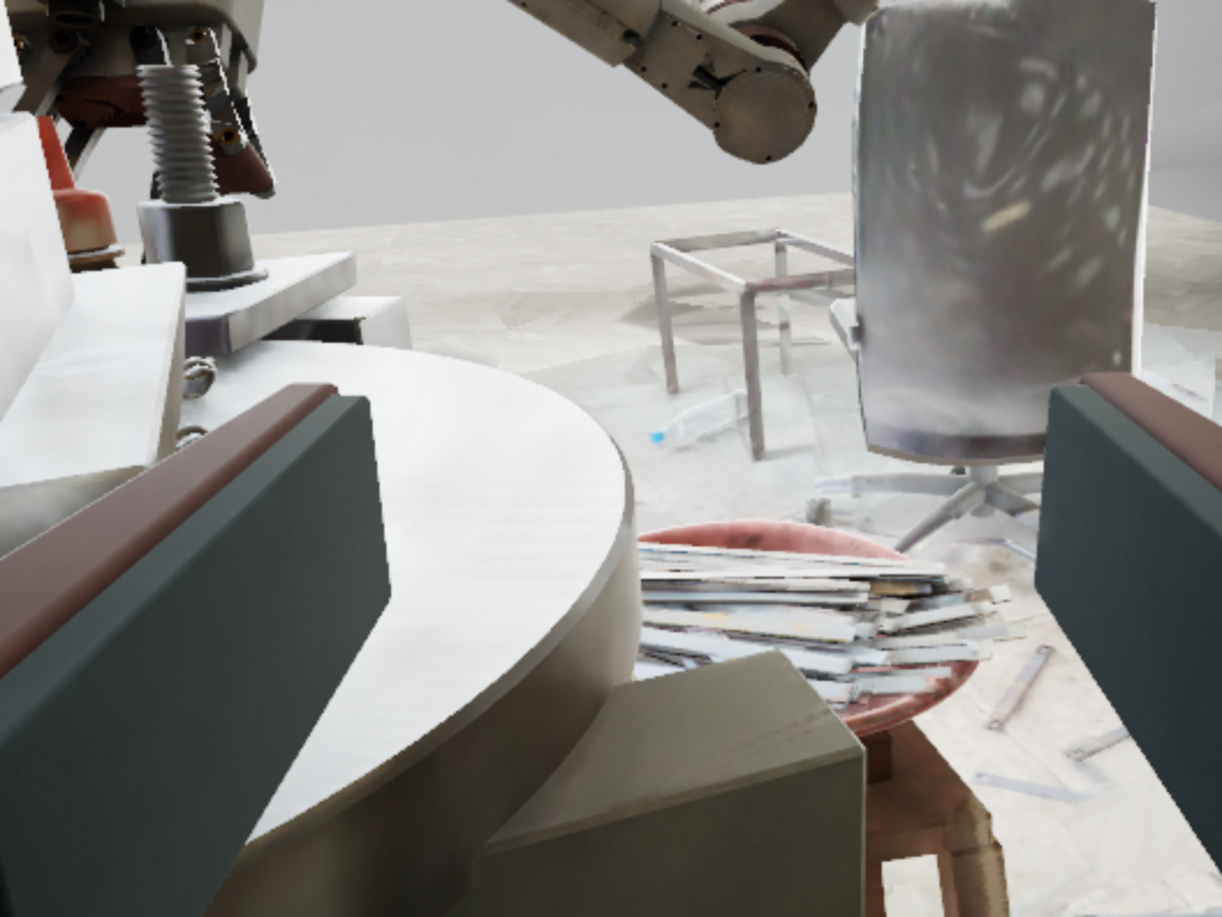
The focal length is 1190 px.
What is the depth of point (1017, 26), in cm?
135.8
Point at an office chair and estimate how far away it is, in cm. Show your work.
Pixel: (1019, 255)
Endpoints: (854, 263), (1143, 286)
Span in the image = √((1143 - 854)² + (286 - 263)²) = 290 px
Physical span ≈ 42.6 cm
Distance from the camera = focal length × physical span / span in the image = 1190 × 42.6 / 290 = 174.8 cm
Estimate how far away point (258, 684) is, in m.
0.076
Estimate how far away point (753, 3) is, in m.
0.723
